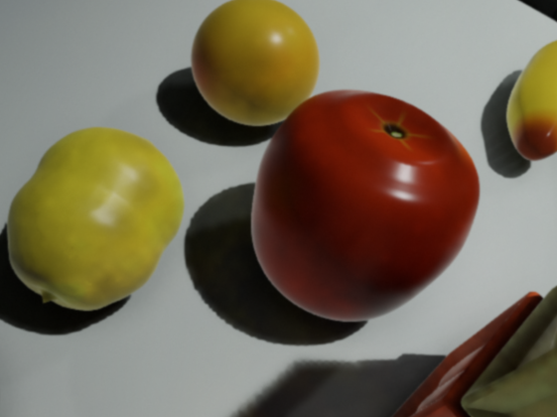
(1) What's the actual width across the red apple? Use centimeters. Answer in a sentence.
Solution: I'd say 6.6 cm.
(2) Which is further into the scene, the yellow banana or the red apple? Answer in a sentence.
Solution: That's the yellow banana.
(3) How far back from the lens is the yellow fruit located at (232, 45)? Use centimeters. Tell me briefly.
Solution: Estimated at 19.6 cm.
